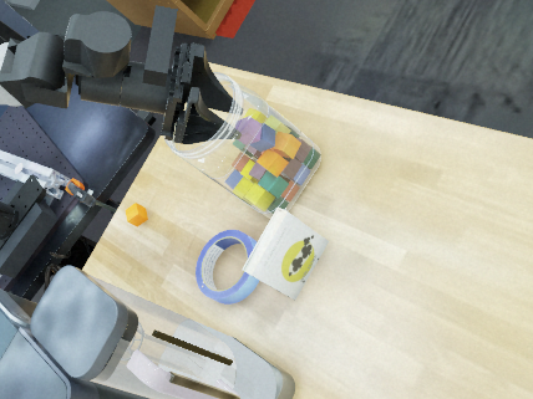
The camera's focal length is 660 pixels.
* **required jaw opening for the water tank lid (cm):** 8.2
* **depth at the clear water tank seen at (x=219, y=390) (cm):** 63.2
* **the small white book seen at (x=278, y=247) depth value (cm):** 79.6
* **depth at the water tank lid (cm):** 61.9
